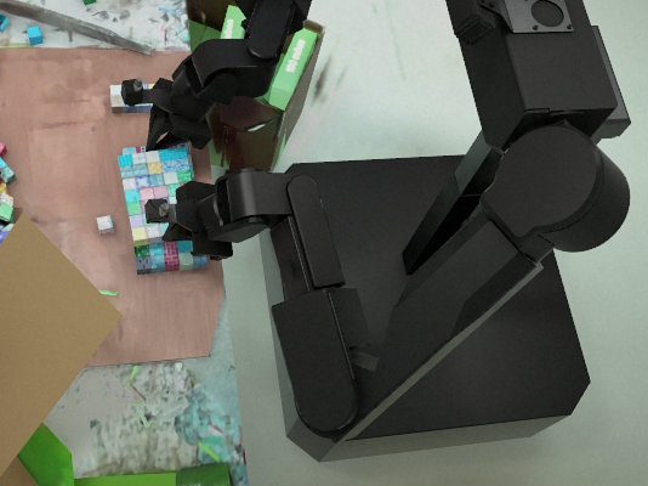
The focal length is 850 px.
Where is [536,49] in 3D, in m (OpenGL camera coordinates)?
(0.242, 0.220, -0.979)

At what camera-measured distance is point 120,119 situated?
1.337 meters

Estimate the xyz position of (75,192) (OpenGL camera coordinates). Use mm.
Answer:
(-372, 76, -1271)

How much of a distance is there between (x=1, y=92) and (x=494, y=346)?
105.1cm

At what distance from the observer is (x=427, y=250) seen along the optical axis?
1.678 metres

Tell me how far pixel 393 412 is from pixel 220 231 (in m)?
0.711

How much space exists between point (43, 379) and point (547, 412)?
1.078 m

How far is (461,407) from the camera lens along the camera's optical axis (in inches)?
66.25

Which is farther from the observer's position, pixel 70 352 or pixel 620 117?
pixel 620 117

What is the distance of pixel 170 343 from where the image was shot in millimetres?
1199

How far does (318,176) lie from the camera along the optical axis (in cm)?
184.7

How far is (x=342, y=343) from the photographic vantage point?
3.361ft

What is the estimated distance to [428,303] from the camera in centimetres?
99.4

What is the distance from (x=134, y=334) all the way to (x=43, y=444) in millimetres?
203

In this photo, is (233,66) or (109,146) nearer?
(233,66)

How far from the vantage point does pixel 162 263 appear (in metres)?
1.226

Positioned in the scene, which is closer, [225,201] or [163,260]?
[225,201]
